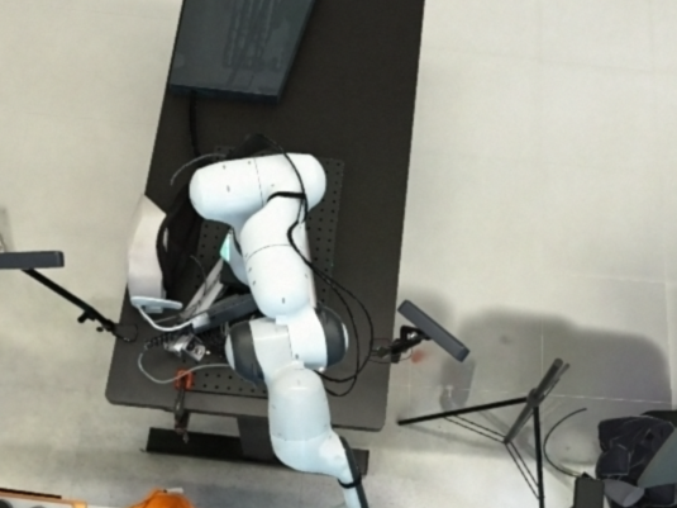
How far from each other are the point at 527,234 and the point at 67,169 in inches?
55.76

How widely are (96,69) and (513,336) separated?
5.113 feet

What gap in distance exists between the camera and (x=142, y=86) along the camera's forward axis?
3.511 metres

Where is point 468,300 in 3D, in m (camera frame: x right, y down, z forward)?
(0.396, 0.141, 3.233)

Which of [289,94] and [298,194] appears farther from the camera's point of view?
[289,94]

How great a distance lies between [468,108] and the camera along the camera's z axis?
353.6 cm

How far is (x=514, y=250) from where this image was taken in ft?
10.878

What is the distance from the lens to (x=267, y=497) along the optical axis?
2.949 metres

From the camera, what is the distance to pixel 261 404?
2.330 metres

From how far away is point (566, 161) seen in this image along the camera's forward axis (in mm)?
3465

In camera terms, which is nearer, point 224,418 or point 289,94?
point 289,94

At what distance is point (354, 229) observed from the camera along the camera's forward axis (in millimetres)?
2524

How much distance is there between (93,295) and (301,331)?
4.665 feet

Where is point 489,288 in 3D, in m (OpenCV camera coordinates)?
(0.462, 0.103, 3.255)

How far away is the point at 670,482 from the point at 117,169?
1.915 metres

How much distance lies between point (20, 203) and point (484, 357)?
144.8 centimetres

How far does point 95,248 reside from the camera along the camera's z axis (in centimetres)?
325.8

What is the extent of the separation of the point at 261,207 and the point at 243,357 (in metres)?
0.314

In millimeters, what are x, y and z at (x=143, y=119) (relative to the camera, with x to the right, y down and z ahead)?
(-599, -412, 3458)

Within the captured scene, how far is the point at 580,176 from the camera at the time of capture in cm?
344.3

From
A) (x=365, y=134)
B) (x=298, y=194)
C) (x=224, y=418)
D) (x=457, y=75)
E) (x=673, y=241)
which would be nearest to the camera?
(x=298, y=194)

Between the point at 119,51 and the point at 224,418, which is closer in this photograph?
the point at 224,418

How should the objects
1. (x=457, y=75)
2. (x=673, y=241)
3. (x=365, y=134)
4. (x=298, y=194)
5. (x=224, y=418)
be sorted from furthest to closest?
(x=457, y=75)
(x=673, y=241)
(x=224, y=418)
(x=365, y=134)
(x=298, y=194)
